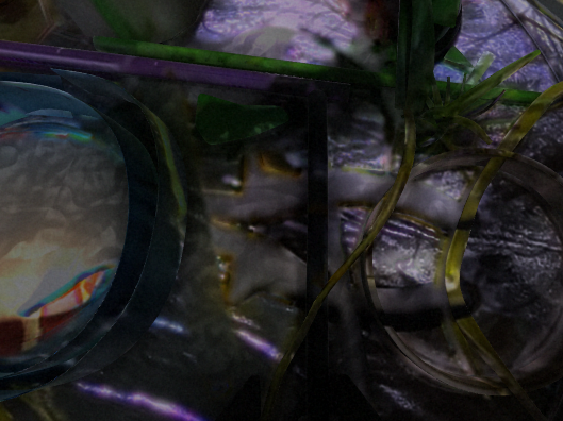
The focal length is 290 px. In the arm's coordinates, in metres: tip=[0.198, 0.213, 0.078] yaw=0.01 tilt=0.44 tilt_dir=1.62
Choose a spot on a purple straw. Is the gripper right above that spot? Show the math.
Purple straw: pixel (35, 53)
Spot straight below the gripper: (299, 384)
Error right in the picture ≈ -0.106 m
Error up in the picture ≈ 0.127 m
Picture right, in the arm's axes = (cos(yaw), sin(yaw)) = (cos(0.01), sin(0.01)) = (1.000, 0.010)
Picture up, in the arm's axes = (-sin(yaw), cos(yaw)) = (-0.010, 1.000)
Move = error right · picture right + error up · picture up = -0.106 · (1.000, 0.010) + 0.127 · (-0.010, 1.000) = (-0.107, 0.126) m
New position = tip + move = (0.198, 0.213) + (-0.107, 0.126) = (0.091, 0.339) m
Distance to move = √((-0.107)² + 0.126²) = 0.165 m
Lined up (within 0.02 m)? 0.165 ≥ 0.02, so no
